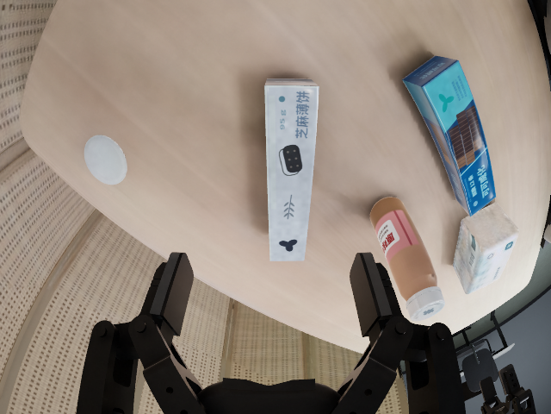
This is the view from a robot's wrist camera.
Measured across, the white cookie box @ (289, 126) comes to 43 mm.
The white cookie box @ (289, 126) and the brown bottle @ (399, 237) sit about 169 mm from each other.
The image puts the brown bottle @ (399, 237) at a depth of 243 mm.
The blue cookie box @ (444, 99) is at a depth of 176 mm.
